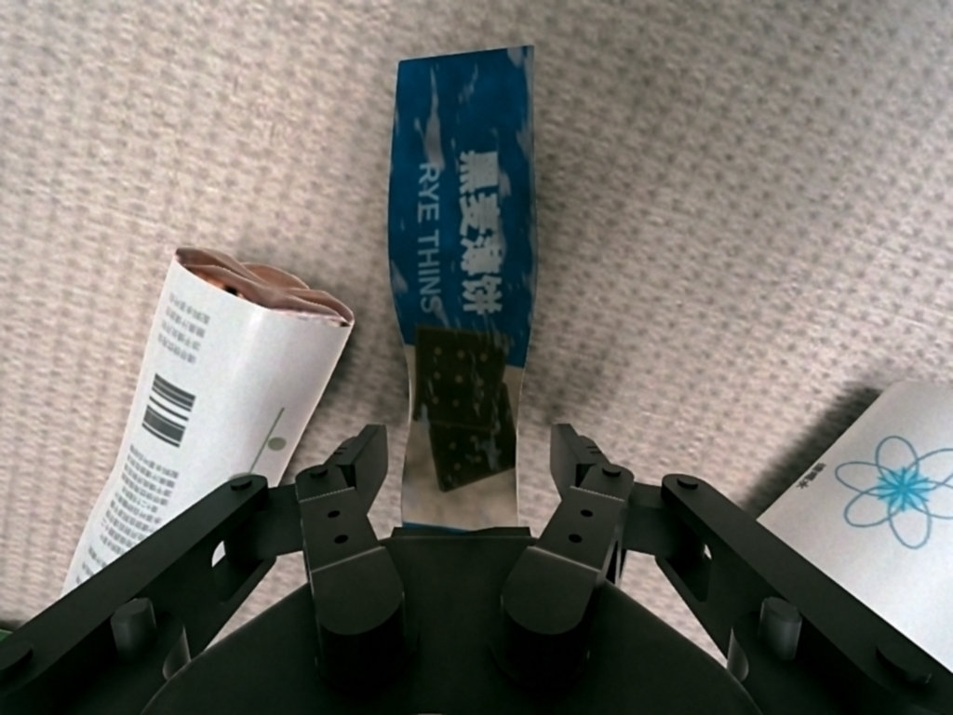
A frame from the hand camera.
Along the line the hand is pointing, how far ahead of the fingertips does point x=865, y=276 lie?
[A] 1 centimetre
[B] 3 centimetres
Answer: [B]
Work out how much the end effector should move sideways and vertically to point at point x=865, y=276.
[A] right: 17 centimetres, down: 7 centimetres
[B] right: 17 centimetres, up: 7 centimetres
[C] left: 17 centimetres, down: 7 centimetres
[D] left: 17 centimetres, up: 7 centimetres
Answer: [B]
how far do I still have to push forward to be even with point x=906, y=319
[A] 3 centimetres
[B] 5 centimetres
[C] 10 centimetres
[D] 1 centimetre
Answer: [A]
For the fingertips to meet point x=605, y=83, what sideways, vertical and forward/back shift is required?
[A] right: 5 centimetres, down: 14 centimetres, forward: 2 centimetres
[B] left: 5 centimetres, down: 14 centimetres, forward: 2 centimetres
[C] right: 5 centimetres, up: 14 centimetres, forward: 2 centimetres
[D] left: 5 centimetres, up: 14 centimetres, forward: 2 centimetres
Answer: [C]
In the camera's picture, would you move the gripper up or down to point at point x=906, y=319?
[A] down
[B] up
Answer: [B]
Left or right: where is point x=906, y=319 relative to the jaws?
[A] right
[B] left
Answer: [A]
